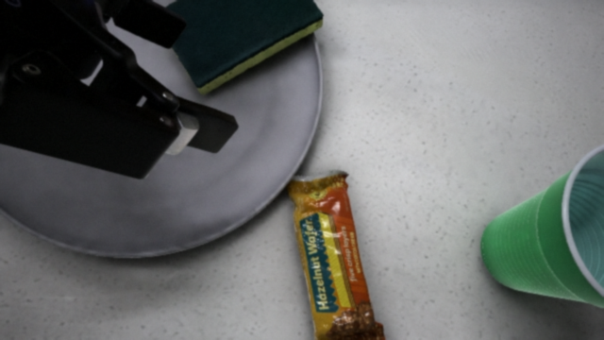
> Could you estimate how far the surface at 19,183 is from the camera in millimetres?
about 295 mm
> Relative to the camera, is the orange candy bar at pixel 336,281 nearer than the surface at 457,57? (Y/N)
Y
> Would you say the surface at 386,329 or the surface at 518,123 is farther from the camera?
the surface at 518,123
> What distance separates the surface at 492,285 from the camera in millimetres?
about 320 mm
